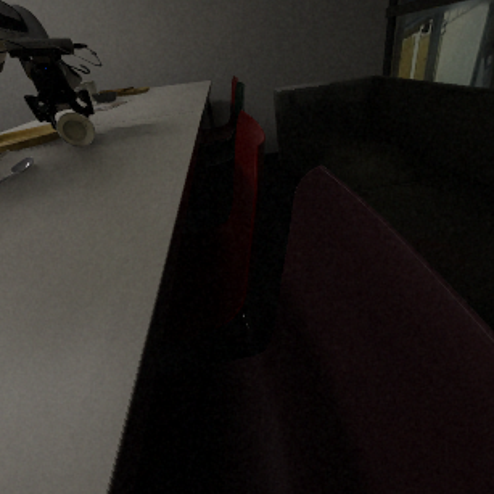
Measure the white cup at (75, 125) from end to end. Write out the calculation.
Actual span ≈ 8.2 cm
Edges: (75, 113), (75, 146)
Span in pixels = 146 − 113 = 33 px
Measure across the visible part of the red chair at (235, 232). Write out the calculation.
Actual span ≈ 43.6 cm
Edges: (217, 327), (257, 120)
Span in pixels = √((257 − 217)² + (327 − 120)²) = 211 px
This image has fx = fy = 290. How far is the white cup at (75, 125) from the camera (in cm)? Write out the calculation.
Distance = focal length × actual span / span in pixels = 290 × 8.2 / 33 = 72.1 cm
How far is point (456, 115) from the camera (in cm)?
129.9
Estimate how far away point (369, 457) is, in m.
0.232
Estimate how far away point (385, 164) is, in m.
1.495
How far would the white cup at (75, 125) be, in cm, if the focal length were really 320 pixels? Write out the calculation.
Distance = focal length × actual span / span in pixels = 320 × 8.2 / 33 = 79.5 cm
